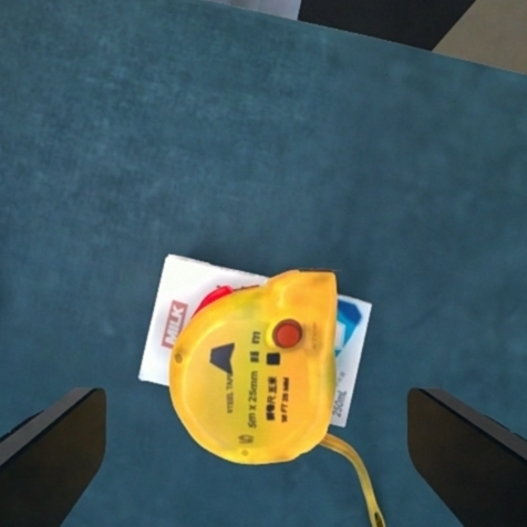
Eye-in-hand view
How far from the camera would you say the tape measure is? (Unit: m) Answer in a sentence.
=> As far as I can tell, the tape measure is 0.108 m from the camera.
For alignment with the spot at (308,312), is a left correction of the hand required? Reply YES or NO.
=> NO
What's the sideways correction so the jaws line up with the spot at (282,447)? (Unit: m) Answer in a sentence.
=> The lateral offset of the spot at (282,447) from the gripper fingertips is 0.011 m to the right.
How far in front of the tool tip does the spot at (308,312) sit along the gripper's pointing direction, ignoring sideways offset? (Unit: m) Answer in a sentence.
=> Looking down the gripper's axis, the fingertips are behind the spot at (308,312) by 0.022 m.
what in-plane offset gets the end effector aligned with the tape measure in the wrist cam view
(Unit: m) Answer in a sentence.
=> The planar move that aligns the end effector with the tape measure is 0.002 m to the left and 0.002 m up.
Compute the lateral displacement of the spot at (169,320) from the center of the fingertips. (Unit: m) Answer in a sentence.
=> The sideways correction needed to align the end effector with the spot at (169,320) is 0.040 m to the left.
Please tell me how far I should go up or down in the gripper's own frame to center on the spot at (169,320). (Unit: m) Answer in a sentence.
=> The TCP, moving up or down in the tool frame to center on the spot at (169,320), needs to go 0.016 m up.
